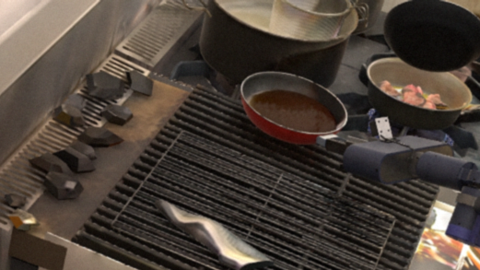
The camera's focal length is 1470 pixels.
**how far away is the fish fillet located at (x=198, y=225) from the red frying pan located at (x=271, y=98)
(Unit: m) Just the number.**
0.41

